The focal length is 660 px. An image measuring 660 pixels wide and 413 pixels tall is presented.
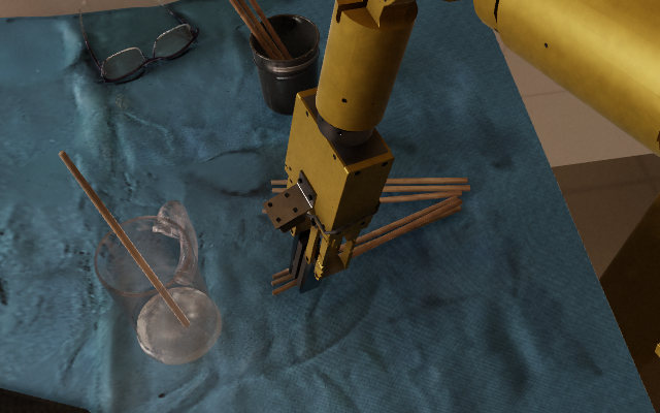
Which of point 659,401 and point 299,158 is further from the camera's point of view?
point 659,401

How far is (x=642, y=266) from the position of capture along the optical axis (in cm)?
90.8

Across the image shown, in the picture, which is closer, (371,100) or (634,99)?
(634,99)

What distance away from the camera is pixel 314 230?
0.566 meters

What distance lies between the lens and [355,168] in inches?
18.22

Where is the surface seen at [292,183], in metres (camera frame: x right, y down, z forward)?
(-0.033, -0.020, 0.577)

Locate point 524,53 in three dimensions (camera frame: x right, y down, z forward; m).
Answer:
(0.091, -0.072, 0.309)

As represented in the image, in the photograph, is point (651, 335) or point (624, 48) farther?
point (651, 335)

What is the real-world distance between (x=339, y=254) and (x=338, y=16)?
365mm

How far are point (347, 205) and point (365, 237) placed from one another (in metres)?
0.237

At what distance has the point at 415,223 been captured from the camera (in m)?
0.709

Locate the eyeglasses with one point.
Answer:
[130,63]

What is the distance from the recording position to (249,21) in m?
0.767

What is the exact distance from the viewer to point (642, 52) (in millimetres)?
245

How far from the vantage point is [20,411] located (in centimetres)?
63.1

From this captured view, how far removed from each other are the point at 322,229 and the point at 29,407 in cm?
35.0

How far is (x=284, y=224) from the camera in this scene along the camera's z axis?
0.535 m

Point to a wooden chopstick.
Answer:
(437, 212)
